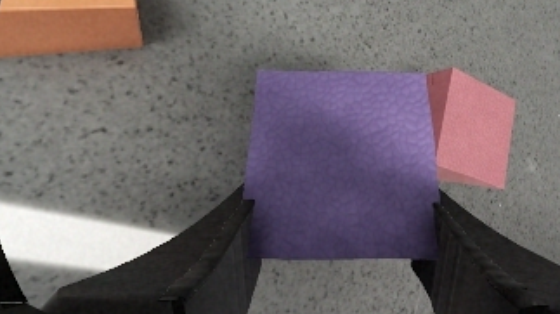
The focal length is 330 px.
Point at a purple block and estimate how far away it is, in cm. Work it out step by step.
Pixel: (342, 129)
Opposite edges: (246, 164), (436, 167)
Size in pixels = sqrt((436 - 246)^2 + (167 - 164)^2) = 190 px
Physical size ≈ 6.0 cm
Distance = focal length * physical size / size in pixels = 330 * 6.0 / 190 = 10.4 cm
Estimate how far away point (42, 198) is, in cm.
15.6
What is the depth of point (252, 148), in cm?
10.8
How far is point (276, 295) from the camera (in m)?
0.201
